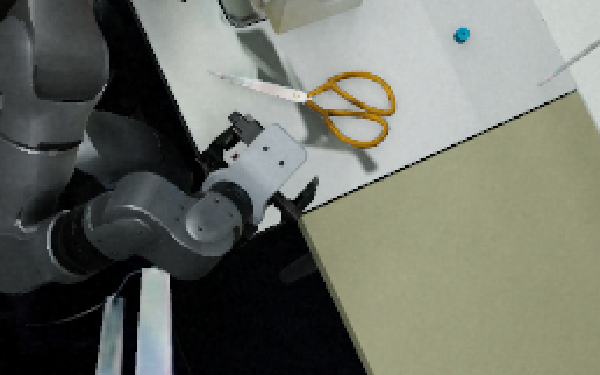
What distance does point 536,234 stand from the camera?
3.345 feet

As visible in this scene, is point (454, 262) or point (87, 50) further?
point (454, 262)

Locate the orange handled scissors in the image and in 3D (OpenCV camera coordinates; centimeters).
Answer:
[305, 96], at (1.0, -12.6, 99.7)

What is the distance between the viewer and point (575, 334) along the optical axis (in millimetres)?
1000

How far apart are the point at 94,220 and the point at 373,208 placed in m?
0.443

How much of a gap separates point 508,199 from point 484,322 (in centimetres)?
18.1

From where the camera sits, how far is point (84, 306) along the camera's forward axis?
108.8 cm

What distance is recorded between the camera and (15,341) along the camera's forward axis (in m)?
1.068

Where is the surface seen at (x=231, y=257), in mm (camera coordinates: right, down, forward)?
(-151, 157, 1689)

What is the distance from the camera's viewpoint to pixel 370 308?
0.964m

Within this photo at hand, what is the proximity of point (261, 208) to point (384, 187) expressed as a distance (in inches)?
13.36

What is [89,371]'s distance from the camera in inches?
42.01

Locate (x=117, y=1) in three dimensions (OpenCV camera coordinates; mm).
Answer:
(-428, -445, 1763)

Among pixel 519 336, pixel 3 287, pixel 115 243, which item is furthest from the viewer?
pixel 519 336

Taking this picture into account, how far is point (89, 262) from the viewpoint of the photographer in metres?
0.657

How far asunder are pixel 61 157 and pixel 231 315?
3.438 feet

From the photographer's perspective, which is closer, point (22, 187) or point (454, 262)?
point (22, 187)

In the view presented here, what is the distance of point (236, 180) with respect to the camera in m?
0.694
